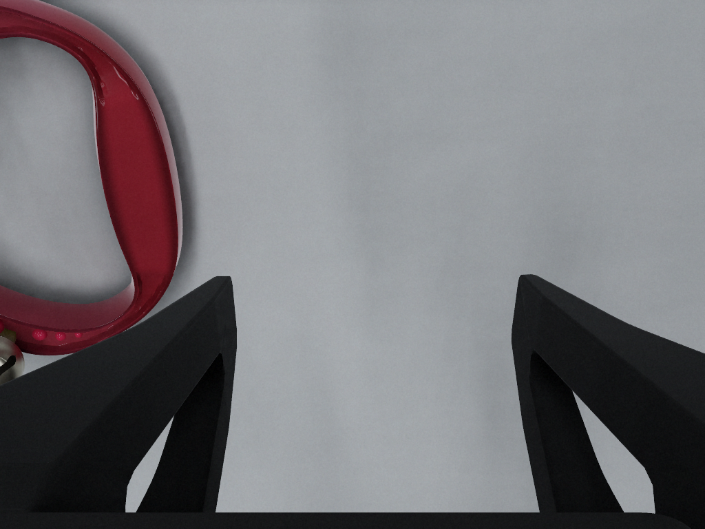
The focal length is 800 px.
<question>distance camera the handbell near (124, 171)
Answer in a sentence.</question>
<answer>Seen from the camera, the handbell near (124, 171) lies at a depth of 20.6cm.</answer>
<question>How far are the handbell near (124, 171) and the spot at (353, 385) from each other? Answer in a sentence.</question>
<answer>Taking depth into account, the handbell near (124, 171) and the spot at (353, 385) are 10.5cm apart.</answer>
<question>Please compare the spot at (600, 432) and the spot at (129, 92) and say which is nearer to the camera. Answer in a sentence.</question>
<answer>The nearer to the camera, of the spot at (600, 432) and the spot at (129, 92), is the spot at (129, 92).</answer>
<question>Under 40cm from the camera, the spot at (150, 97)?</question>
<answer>Yes.</answer>
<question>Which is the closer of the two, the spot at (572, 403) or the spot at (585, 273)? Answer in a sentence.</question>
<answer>Between the spot at (572, 403) and the spot at (585, 273), the one that comes first in depth is the spot at (572, 403).</answer>
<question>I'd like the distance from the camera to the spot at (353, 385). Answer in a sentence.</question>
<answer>The camera sees the spot at (353, 385) at a depth of 26.5cm.</answer>
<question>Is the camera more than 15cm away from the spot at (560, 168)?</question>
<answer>Yes.</answer>
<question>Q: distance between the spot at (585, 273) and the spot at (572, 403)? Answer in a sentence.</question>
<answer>The 3D distance between the spot at (585, 273) and the spot at (572, 403) comes to 12.0cm.</answer>
